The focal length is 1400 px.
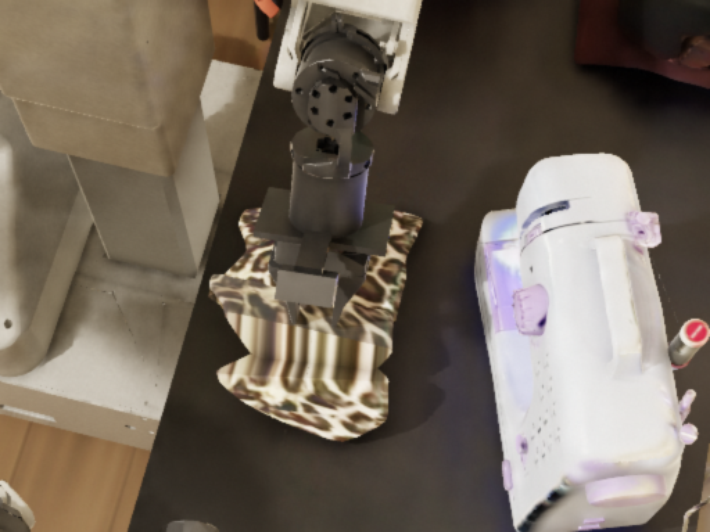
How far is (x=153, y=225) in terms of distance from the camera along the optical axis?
1.632 m

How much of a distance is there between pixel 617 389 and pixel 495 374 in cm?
21.3

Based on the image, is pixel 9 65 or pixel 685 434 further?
pixel 9 65

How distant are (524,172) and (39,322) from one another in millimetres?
672

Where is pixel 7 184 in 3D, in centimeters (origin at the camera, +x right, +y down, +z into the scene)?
(-39.4, -9.2, 158.3)

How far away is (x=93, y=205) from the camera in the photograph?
1.622m

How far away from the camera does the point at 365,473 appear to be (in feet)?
3.880

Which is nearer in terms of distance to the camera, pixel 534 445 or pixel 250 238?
pixel 534 445

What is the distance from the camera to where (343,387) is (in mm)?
1133

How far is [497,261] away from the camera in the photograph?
1.178 m

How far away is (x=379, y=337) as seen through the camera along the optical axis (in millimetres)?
1149

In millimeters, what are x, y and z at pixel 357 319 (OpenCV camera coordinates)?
(2, 44, 1160)

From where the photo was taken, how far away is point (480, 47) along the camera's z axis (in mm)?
1338

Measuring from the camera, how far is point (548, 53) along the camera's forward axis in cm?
133.7

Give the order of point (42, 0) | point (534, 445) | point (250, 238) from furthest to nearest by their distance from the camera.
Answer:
point (250, 238) > point (42, 0) > point (534, 445)

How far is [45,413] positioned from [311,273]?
91.6 cm

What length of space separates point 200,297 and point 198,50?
304 mm
